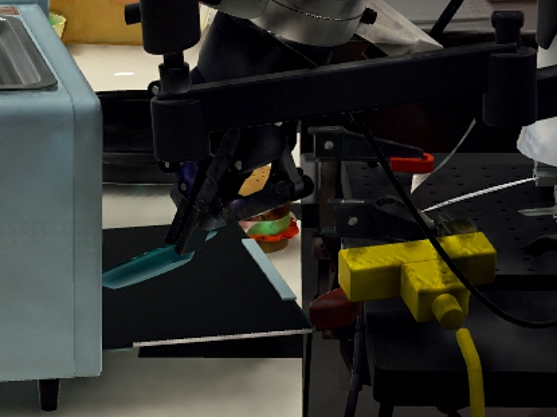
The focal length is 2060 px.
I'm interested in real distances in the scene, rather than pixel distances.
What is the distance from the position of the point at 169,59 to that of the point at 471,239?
377 mm

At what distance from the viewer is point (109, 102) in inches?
78.09

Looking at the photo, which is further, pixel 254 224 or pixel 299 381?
pixel 254 224

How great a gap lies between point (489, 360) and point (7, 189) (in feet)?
1.182

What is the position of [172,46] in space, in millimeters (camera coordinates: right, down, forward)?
(-59, -90, 1148)

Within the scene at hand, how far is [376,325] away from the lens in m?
1.450

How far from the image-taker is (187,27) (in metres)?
1.148

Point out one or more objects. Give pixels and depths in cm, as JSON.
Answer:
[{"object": "shiny teal disc", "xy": [146, 270], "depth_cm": 133.6}]

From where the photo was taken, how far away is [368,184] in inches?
69.16

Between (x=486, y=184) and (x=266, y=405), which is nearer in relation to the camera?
(x=266, y=405)

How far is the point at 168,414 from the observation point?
4.231 ft

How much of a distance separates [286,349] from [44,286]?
0.223 m

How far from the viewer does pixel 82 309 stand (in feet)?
4.117

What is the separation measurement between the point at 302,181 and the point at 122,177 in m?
0.541

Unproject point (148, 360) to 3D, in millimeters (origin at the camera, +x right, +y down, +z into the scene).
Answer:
(-87, 102, 1382)

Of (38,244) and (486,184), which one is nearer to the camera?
(38,244)

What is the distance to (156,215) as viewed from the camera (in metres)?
1.706

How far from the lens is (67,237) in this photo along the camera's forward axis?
1.240m
